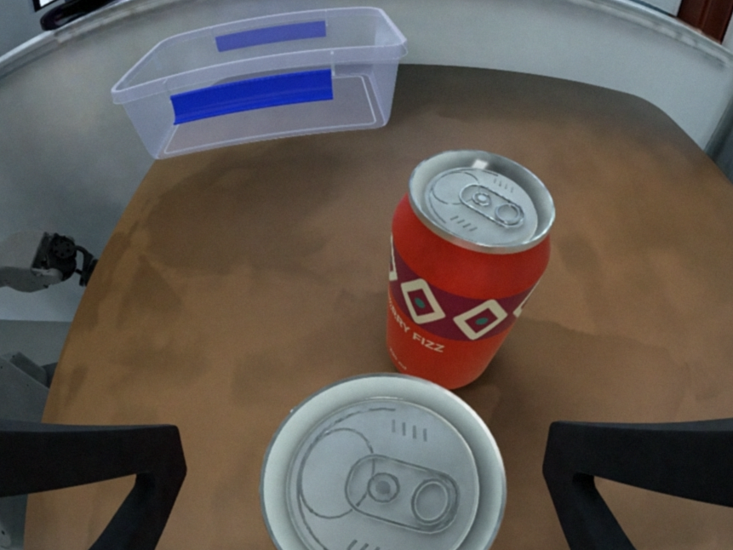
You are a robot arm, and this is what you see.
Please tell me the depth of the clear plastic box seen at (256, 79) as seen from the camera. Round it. It's roughly 29 cm from the lens.
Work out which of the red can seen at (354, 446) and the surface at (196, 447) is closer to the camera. The red can seen at (354, 446) is closest.
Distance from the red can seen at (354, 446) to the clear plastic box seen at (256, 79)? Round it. About 32 cm.
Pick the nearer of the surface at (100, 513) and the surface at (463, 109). Looks like the surface at (100, 513).
